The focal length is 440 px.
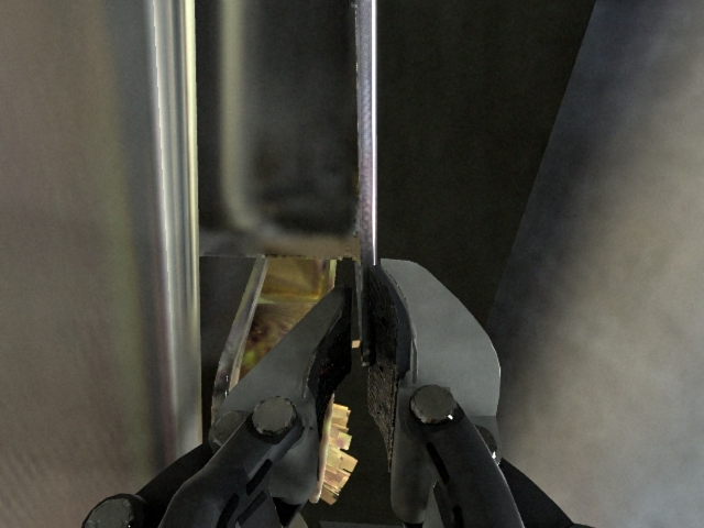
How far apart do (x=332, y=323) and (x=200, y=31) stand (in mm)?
70

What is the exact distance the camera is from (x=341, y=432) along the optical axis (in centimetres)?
16.5

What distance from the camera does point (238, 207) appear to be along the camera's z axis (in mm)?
109

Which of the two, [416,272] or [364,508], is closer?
[416,272]

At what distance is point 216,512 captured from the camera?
6.4 cm

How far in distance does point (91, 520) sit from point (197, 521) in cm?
2.7

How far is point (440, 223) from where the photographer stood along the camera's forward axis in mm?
555

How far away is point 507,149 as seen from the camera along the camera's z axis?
0.514m

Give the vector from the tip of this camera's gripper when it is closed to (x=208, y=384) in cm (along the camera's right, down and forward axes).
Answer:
(-5.0, 3.1, 1.1)

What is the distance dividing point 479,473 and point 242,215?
3.06 inches

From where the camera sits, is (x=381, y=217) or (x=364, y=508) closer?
(x=381, y=217)

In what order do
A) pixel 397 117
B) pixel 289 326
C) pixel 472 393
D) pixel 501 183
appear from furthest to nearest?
pixel 501 183 → pixel 397 117 → pixel 289 326 → pixel 472 393

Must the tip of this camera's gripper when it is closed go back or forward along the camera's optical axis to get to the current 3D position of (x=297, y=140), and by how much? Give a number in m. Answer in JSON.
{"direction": "back", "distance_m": 0.033}

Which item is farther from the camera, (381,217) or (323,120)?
(381,217)

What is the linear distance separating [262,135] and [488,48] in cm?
44.7

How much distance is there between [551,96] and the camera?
1.601 ft

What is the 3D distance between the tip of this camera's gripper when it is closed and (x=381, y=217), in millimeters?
423

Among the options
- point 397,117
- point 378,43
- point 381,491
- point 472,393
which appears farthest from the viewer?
point 381,491

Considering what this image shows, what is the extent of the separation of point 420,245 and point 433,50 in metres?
0.226

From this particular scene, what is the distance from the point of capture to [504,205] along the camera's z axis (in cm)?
54.5

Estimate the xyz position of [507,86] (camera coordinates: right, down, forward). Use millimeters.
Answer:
(170, -194, 482)

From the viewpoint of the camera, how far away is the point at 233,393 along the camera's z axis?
9.6 centimetres

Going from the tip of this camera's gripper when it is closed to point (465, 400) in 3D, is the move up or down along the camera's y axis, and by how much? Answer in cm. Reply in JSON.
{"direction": "down", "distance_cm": 2.0}

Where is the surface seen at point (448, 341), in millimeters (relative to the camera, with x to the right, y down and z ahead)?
(18, 15, 84)

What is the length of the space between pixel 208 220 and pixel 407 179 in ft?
1.433

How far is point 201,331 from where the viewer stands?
15.4 cm

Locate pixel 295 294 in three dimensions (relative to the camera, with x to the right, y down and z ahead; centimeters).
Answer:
(-2.9, 1.6, 23.0)
